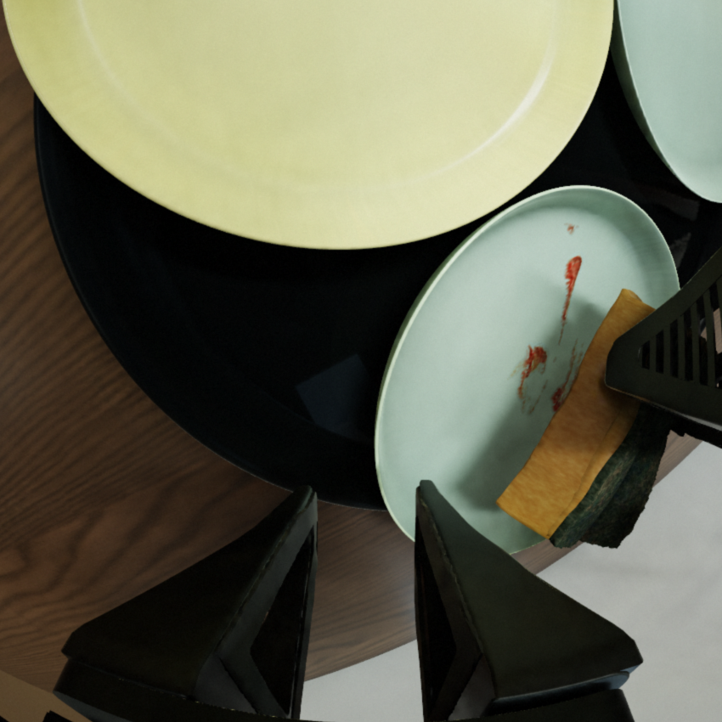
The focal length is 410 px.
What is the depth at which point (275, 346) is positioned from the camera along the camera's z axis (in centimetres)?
14.4

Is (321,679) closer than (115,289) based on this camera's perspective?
No

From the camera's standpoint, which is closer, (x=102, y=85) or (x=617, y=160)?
(x=102, y=85)

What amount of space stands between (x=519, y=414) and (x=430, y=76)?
0.149 meters

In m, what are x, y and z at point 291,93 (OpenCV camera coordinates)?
(-0.020, -0.072, 0.092)

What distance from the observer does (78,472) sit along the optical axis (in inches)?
5.77

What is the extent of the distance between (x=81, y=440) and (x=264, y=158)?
13.3 centimetres

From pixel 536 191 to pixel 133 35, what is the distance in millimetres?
149

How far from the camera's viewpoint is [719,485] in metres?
0.338

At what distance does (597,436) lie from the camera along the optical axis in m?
0.122

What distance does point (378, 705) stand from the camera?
0.316 metres

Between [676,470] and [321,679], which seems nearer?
[321,679]

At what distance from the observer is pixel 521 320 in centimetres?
16.2

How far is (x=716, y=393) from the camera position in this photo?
2.95 inches

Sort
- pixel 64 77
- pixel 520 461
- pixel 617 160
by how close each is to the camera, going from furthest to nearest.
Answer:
pixel 520 461 > pixel 617 160 > pixel 64 77

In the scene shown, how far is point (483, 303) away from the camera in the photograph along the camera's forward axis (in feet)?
0.502

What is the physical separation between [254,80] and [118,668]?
0.123m

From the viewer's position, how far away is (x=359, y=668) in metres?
0.355

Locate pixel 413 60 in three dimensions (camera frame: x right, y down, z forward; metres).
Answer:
(0.015, -0.091, 0.099)

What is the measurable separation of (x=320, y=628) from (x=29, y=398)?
0.903 feet

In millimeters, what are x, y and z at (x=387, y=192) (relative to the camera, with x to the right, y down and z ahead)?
(8, -53, 120)

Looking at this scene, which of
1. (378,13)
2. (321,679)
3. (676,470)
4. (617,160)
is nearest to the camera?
(378,13)

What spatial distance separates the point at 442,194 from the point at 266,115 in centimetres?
6.1
